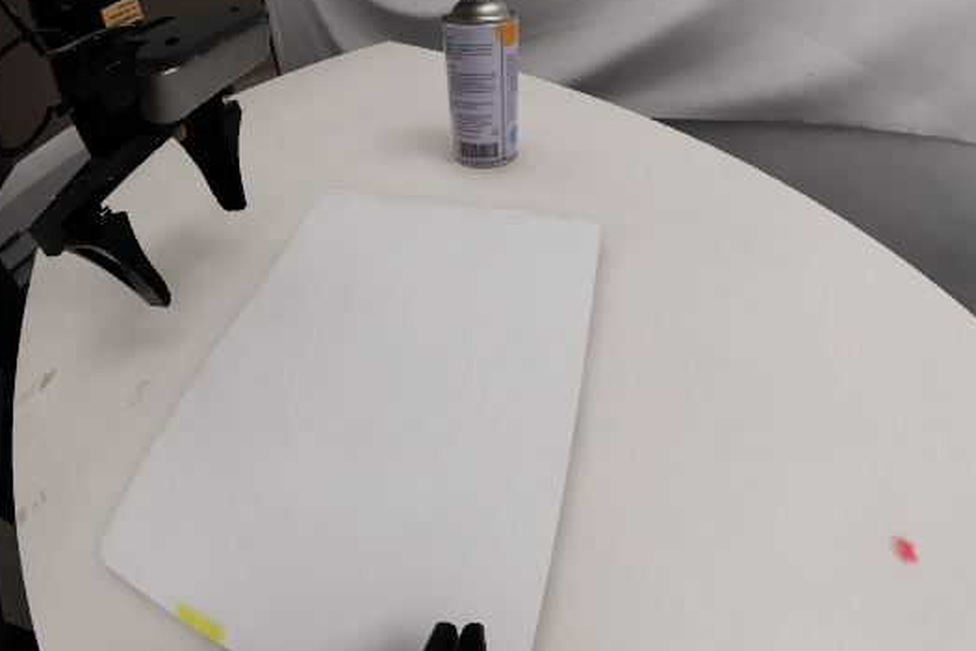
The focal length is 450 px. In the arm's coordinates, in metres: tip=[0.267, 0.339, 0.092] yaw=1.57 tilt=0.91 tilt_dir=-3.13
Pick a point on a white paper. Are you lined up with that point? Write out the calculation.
White paper: pixel (451, 370)
Spot straight below the gripper: (473, 646)
Offset right in the image ≈ -0.016 m
Offset up in the image ≈ 0.132 m
Image right, in the arm's axes = (cos(yaw), sin(yaw)) = (cos(1.57), sin(1.57)) = (0.001, 1.000)
Image up, in the arm's axes = (-sin(yaw), cos(yaw)) = (-1.000, 0.001)
Move = offset right · image right + offset up · image up = -0.016 · (0.001, 1.000) + 0.132 · (-1.000, 0.001) = (-0.132, -0.016) m
New position = tip + move = (0.267, 0.339) + (-0.132, -0.016) = (0.135, 0.323) m
Length of the move = √((-0.132)² + (-0.016)²) = 0.133 m
Lined up (within 0.02 m)? 0.133 ≥ 0.02, so no
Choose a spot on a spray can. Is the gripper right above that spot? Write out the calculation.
Spray can: pixel (479, 106)
Spot straight below the gripper: (473, 646)
Offset right in the image ≈ -0.010 m
Offset up in the image ≈ 0.348 m
Image right, in the arm's axes = (cos(yaw), sin(yaw)) = (cos(1.57), sin(1.57)) = (0.001, 1.000)
Image up, in the arm's axes = (-sin(yaw), cos(yaw)) = (-1.000, 0.001)
Move = offset right · image right + offset up · image up = -0.010 · (0.001, 1.000) + 0.348 · (-1.000, 0.001) = (-0.348, -0.010) m
New position = tip + move = (0.267, 0.339) + (-0.348, -0.010) = (-0.081, 0.329) m
Length of the move = √((-0.348)² + (-0.010)²) = 0.348 m
Lined up (within 0.02 m)? 0.348 ≥ 0.02, so no
